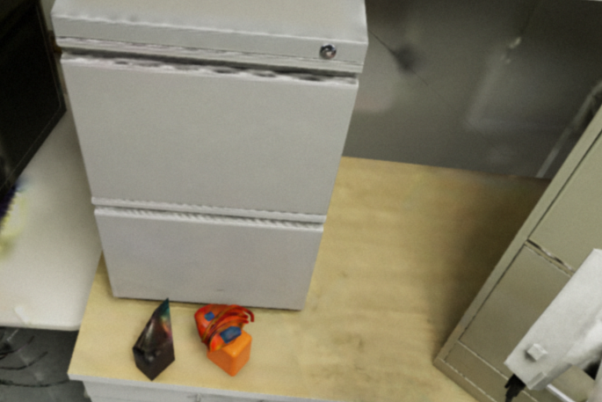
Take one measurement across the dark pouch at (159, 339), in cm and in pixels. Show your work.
Physical size ~ 6.7 cm
Endpoints: (136, 342), (173, 338)
Size in pixels = sqrt((173 - 136)**2 + (342 - 338)**2) = 37 px
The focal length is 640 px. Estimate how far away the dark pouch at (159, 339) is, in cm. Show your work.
Distance from the camera = focal length * physical size / size in pixels = 640 * 6.7 / 37 = 115.9 cm
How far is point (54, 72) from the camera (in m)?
1.74
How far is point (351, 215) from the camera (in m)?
1.49
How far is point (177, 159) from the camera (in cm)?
94.0
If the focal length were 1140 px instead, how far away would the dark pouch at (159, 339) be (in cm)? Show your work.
Distance from the camera = focal length * physical size / size in pixels = 1140 * 6.7 / 37 = 206.4 cm
